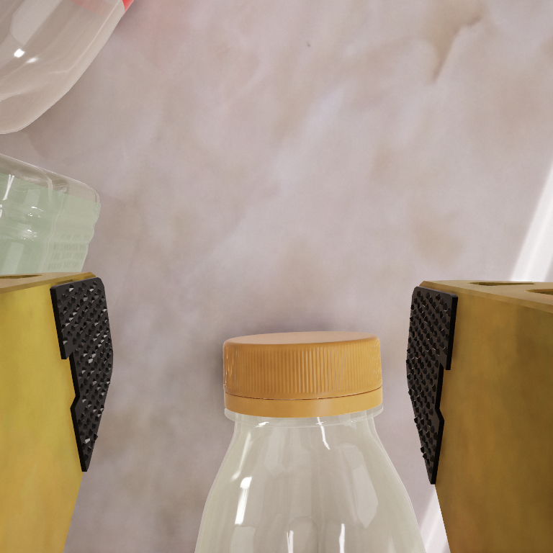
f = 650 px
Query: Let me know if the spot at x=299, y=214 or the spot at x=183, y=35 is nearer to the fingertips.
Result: The spot at x=299, y=214.
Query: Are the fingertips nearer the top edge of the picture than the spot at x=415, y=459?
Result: Yes.
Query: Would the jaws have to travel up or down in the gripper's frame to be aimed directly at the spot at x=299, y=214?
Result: Down.
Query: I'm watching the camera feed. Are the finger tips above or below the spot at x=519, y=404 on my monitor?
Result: Above.
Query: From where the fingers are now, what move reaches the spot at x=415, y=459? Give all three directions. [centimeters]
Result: 4.4cm right / 9.1cm down / 7.8cm forward.
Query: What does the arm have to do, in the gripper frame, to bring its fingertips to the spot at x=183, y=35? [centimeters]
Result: 2.5cm left / 2.4cm up / 12.8cm forward.
